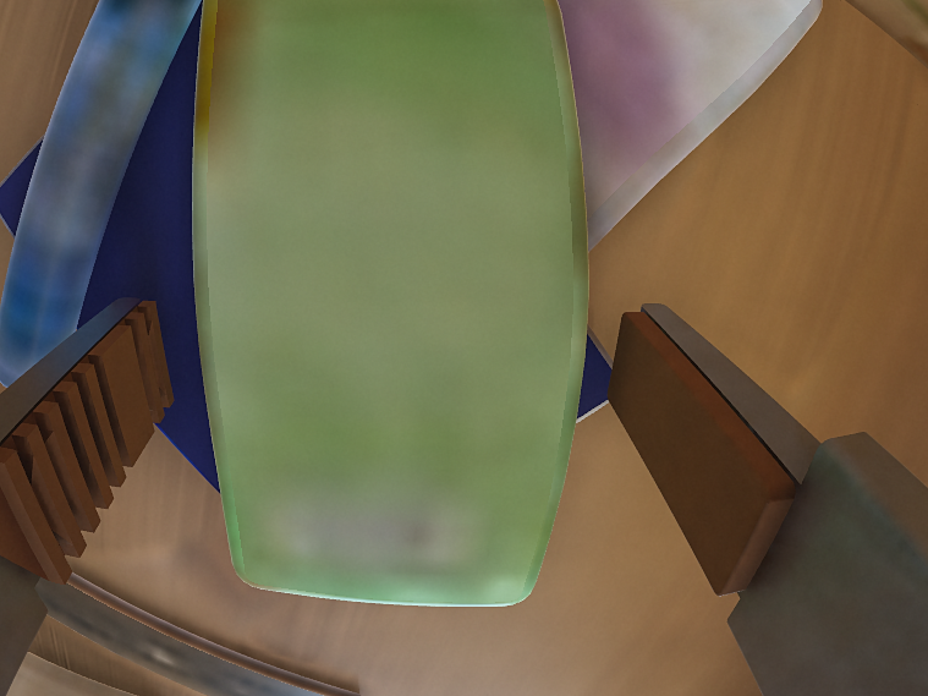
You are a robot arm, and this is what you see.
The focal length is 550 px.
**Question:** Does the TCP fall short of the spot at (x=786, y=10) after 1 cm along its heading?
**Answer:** yes

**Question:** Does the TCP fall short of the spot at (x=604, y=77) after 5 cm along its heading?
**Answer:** no

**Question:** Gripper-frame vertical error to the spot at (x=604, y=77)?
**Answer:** up 3.8 cm

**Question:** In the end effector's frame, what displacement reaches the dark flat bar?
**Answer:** left 5.9 cm / down 11.7 cm / forward 1.1 cm

